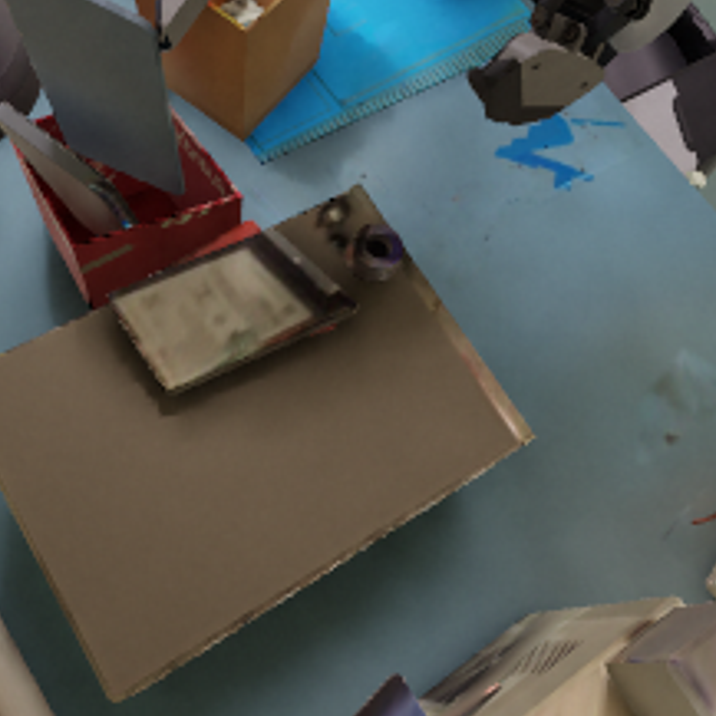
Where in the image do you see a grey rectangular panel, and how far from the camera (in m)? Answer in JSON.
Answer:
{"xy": [117, 107], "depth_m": 0.419}

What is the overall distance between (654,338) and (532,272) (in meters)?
0.112

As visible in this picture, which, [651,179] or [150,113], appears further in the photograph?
[651,179]

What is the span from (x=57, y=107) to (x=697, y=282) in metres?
0.515

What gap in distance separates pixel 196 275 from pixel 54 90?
128mm

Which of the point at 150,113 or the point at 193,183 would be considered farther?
the point at 193,183

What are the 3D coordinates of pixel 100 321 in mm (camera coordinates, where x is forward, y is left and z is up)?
(426, 140, 20)

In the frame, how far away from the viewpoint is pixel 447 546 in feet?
1.824

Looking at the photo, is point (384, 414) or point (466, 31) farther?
point (466, 31)

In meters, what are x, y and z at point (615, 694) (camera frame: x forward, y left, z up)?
(0.356, -0.116, -0.152)

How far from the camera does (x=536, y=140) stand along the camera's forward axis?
2.287ft

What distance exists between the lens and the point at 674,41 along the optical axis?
1.482 m

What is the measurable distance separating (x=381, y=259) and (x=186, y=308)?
0.360 feet

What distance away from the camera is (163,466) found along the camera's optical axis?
40.4cm

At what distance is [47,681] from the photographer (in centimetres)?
48.1

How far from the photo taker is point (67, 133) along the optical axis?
47.5 cm

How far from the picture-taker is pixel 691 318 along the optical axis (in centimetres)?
65.9

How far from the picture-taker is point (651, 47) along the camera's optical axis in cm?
146.8
